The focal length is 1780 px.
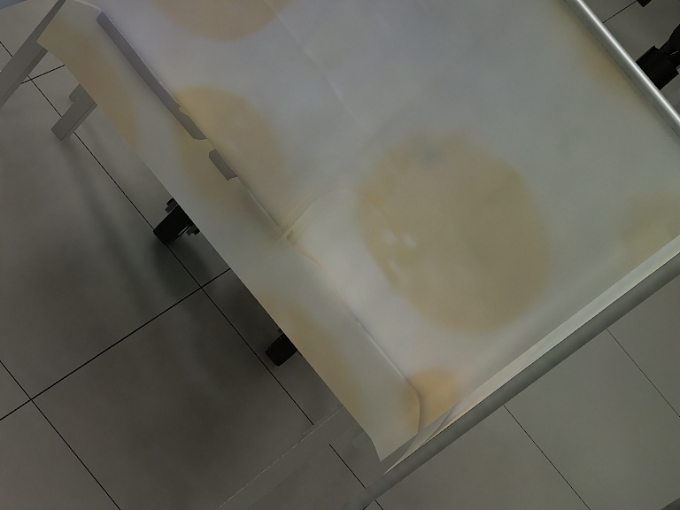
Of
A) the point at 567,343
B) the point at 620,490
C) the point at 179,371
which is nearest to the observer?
the point at 567,343

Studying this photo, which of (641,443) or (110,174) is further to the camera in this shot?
(641,443)

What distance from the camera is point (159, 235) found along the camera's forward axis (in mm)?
3853

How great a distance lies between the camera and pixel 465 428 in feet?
8.784

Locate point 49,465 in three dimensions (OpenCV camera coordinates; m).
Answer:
(-0.553, 0.400, 3.380)

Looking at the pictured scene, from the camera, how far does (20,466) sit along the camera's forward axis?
3337 millimetres

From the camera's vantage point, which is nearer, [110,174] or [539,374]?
[539,374]

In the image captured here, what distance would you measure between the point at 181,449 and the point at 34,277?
1.509 feet

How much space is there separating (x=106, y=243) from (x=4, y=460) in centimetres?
65.3

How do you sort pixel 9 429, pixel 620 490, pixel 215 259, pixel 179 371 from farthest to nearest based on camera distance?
1. pixel 620 490
2. pixel 215 259
3. pixel 179 371
4. pixel 9 429

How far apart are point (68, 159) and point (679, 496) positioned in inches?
72.83

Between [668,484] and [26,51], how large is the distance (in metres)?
2.230

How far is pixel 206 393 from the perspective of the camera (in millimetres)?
3751

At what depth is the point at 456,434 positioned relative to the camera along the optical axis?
8.823 feet

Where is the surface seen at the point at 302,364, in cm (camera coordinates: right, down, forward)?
(-8.4, 24.5, 399.1)

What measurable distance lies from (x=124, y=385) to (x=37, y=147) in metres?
0.590

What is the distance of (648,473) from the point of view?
4.594m

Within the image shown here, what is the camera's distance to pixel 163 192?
4021mm

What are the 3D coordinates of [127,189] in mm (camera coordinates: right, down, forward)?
(-473, -147, 3951)

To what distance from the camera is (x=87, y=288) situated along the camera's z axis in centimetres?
370.4

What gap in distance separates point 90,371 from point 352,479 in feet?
2.174

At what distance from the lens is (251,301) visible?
4.001 meters

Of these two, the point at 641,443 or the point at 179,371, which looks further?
the point at 641,443
